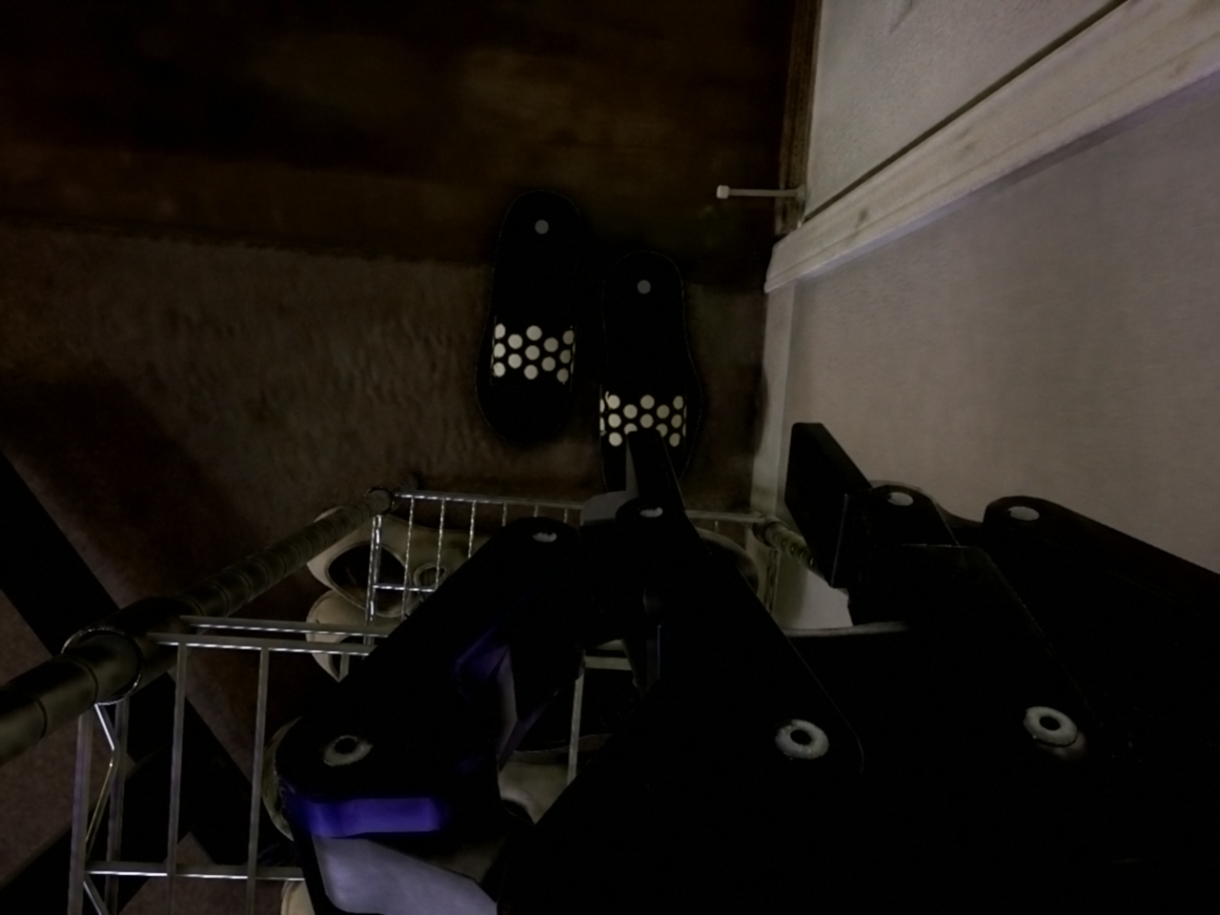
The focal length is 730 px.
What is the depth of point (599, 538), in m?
0.128
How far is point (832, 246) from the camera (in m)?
0.666
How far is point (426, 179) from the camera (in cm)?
83.2
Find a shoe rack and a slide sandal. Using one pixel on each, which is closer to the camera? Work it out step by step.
Shoe rack: at (132, 657), depth ≈ 26.7 cm
Slide sandal: at (518, 329), depth ≈ 79.1 cm
Comparison: 26.7 < 79.1
Closer: shoe rack
